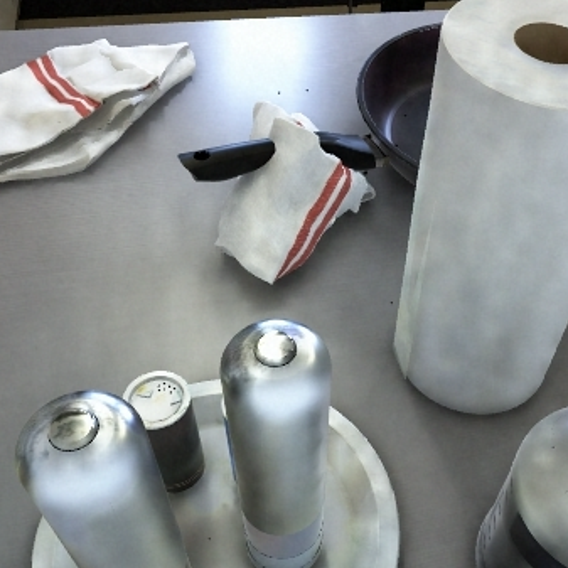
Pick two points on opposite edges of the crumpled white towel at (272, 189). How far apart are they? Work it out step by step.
Real size ≈ 12.5 cm
Endpoints: (215, 244), (320, 145)
Size in pixels = sqrt((320 - 215)^2 + (244 - 145)^2) = 144 px
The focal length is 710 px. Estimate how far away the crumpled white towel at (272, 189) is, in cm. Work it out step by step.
Depth = focal length * real size / size in pixels = 710 * 12.5 / 144 = 61.6 cm
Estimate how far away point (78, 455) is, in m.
0.269
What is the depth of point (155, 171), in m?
0.700
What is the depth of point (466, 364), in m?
0.505
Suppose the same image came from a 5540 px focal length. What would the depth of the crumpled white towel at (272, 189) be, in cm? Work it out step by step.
Depth = focal length * real size / size in pixels = 5540 * 12.5 / 144 = 480.9 cm
